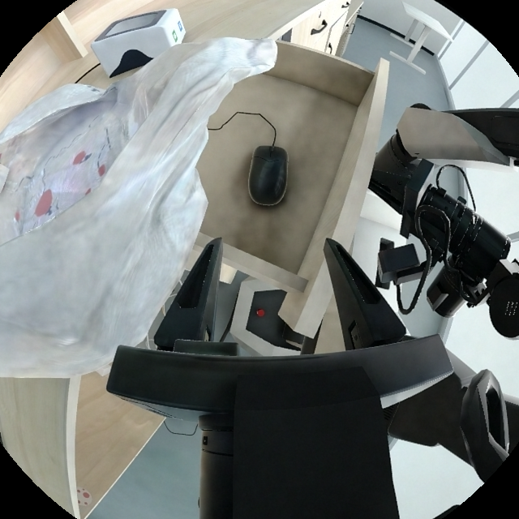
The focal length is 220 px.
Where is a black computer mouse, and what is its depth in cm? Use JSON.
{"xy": [264, 158], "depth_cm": 27.1}
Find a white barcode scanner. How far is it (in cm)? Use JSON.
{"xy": [122, 57], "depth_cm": 16.0}
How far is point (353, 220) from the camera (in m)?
0.174
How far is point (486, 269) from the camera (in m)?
0.138
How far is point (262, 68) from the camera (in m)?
0.103
